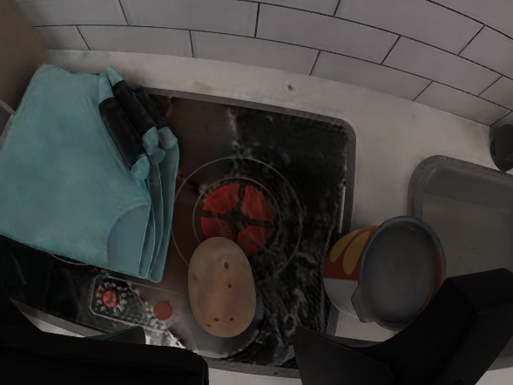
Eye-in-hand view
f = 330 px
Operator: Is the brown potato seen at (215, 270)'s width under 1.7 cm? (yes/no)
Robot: No.
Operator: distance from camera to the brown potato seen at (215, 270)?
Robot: 18.4 cm.
